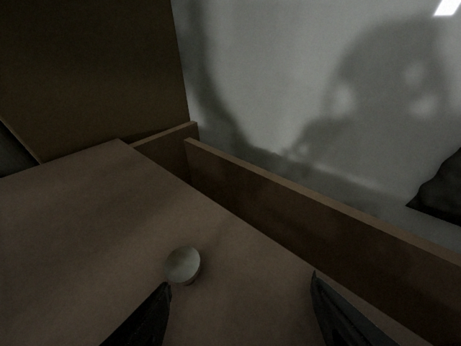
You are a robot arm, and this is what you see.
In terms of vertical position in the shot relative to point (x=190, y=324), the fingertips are further up.
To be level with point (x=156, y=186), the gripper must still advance 11 cm.
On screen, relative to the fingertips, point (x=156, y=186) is higher.
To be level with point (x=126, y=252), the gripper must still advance 4 cm.
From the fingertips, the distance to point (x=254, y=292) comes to 3 cm.
